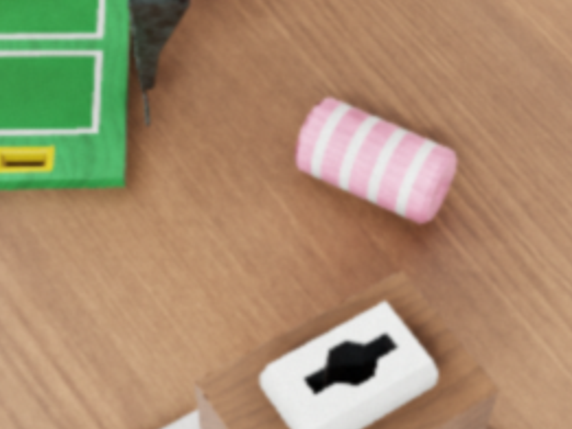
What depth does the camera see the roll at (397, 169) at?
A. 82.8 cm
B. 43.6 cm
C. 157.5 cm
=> B. 43.6 cm
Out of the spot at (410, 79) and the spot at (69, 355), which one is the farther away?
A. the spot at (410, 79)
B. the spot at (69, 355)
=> A. the spot at (410, 79)
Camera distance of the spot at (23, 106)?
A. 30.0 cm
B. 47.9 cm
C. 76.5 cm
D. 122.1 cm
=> B. 47.9 cm
